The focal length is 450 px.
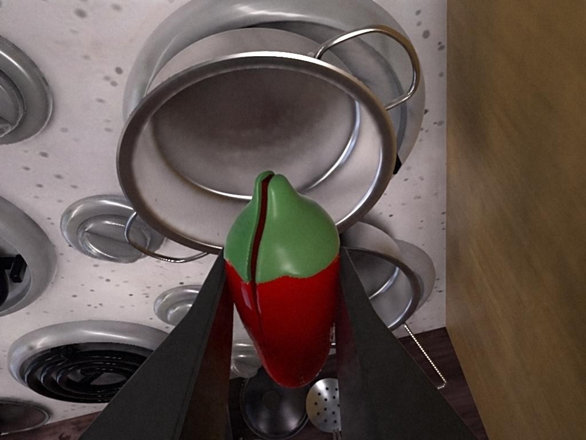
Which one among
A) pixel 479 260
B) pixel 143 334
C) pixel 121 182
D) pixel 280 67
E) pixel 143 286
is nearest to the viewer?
pixel 280 67

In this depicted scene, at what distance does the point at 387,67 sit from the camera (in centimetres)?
17.9

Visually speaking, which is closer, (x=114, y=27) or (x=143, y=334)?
(x=114, y=27)

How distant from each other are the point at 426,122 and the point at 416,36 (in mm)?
46

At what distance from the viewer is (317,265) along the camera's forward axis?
0.110m

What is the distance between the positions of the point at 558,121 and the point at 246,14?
101 millimetres

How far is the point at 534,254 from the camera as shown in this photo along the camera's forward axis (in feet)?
0.494

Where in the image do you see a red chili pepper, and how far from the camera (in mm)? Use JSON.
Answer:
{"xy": [271, 266], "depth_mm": 107}

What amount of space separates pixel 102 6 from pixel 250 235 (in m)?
0.103

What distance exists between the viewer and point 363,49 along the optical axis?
0.173 metres

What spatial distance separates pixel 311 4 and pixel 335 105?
3.6 centimetres

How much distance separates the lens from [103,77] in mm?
171

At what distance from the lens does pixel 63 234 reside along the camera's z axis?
0.229 metres

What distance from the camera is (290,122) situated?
17.3 centimetres

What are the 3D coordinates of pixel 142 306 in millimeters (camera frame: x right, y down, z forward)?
(-102, 59, 301)

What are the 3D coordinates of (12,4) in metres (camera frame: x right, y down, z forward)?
(-0.093, -0.071, 0.148)

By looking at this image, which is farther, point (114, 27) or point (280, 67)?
point (114, 27)

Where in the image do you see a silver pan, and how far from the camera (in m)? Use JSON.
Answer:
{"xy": [197, 177], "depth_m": 0.190}

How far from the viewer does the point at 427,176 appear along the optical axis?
24.0cm
